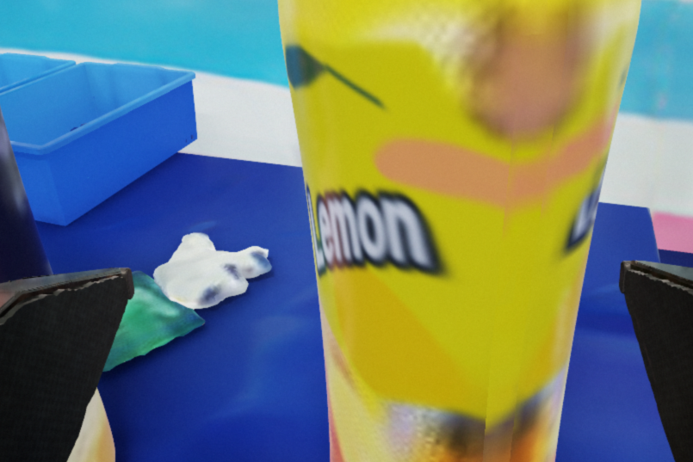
Which one's closer to my fingers, the white tissue or the blue bin @ (39, 113)?
Looks like the white tissue.
Compute the distance along the gripper's forward axis from the finger tips to pixel (620, 10).
About 6 mm, forward only.
Which horizontal and vertical shift centers the end effector on pixel (620, 10)?
38 mm right and 43 mm up in the tool frame.
If the gripper moves 53 mm in the direction it points, is it still short of pixel (332, 372), or not? Answer yes or no.
no
